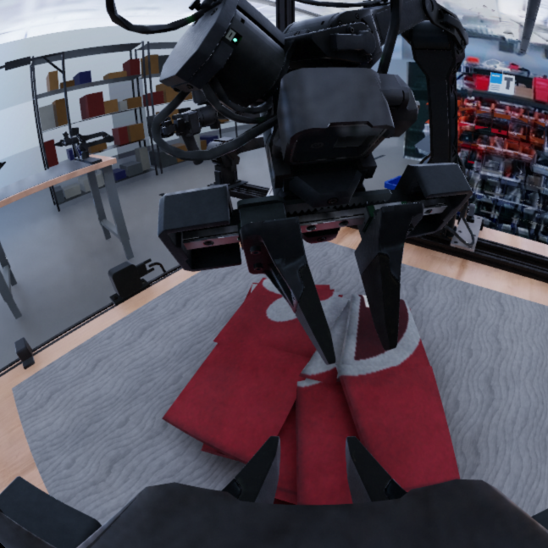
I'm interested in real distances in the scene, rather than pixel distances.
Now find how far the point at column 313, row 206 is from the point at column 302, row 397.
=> Roughly 11.9 centimetres.
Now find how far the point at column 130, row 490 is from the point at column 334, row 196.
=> Roughly 24.2 centimetres.
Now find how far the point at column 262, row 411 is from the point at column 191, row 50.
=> Roughly 21.5 centimetres.
